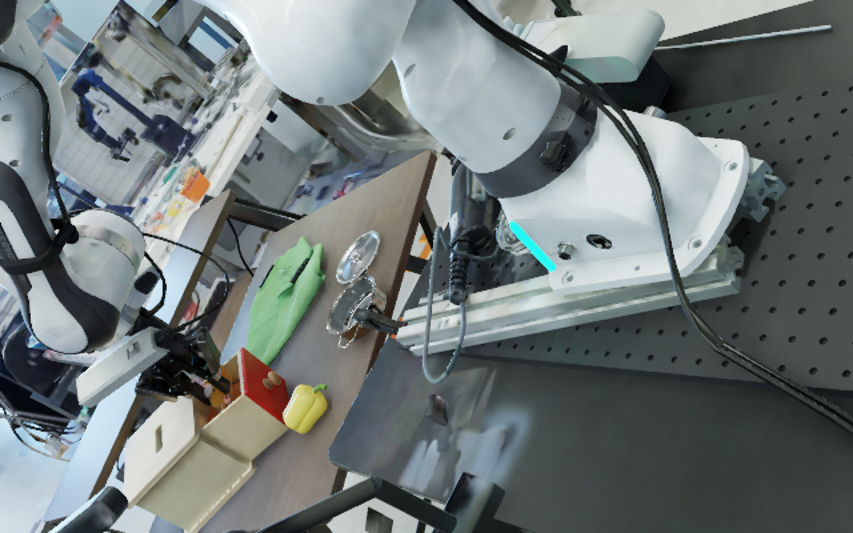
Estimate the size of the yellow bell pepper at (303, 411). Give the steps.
Real size ≈ 6.7 cm
Edge pixels: (294, 430), (317, 385)
Size in pixels = √((317 − 294)² + (430 − 385)²) = 51 px
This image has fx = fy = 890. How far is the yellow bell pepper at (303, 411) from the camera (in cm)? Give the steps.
Depth = focal length × real size ÷ size in pixels = 890 × 6.7 ÷ 51 = 116.9 cm
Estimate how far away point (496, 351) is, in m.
0.929
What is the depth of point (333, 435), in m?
1.155
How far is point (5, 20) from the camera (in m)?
0.723
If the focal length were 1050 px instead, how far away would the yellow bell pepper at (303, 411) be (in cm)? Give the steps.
Depth = focal length × real size ÷ size in pixels = 1050 × 6.7 ÷ 51 = 137.9 cm
